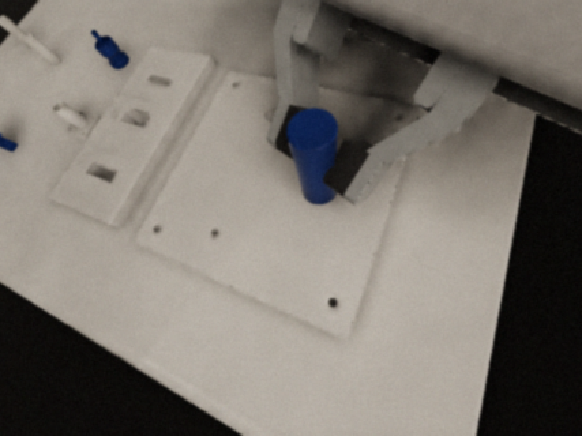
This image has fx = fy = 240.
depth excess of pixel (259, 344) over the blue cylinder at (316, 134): 31 millimeters
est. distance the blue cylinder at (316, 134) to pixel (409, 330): 82 millimeters
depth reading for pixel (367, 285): 103 millimeters
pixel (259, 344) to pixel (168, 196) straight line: 83 millimeters
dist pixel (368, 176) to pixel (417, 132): 18 millimeters
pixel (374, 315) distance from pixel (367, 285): 12 millimeters
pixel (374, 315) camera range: 99 millimeters
